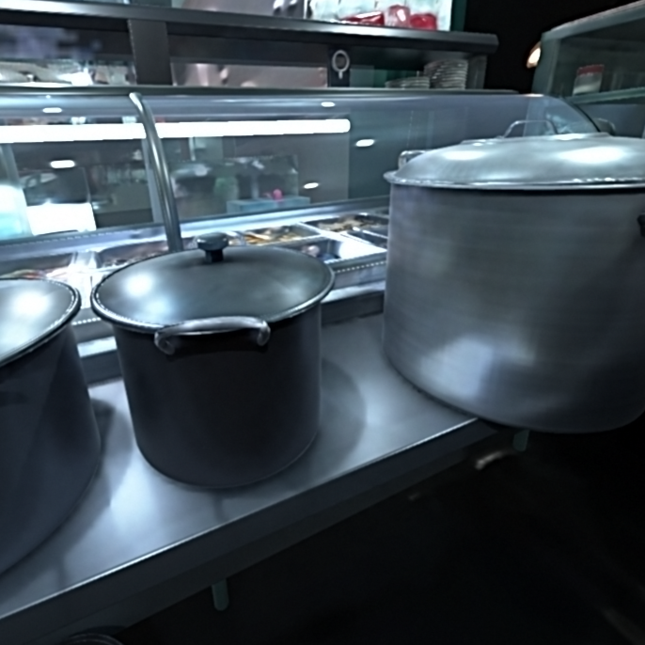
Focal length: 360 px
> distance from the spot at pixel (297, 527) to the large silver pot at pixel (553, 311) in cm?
About 84.7 centimetres
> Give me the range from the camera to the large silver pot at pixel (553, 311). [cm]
About 43.7 centimetres
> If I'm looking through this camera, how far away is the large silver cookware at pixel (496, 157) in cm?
About 42.7 centimetres
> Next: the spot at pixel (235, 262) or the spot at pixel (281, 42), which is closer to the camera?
The spot at pixel (235, 262)
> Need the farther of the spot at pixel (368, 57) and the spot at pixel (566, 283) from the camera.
The spot at pixel (368, 57)
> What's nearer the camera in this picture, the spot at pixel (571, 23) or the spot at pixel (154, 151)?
The spot at pixel (154, 151)
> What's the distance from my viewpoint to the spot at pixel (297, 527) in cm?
About 100.9 centimetres
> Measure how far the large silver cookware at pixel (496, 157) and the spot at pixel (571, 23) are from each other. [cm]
About 120.4 centimetres
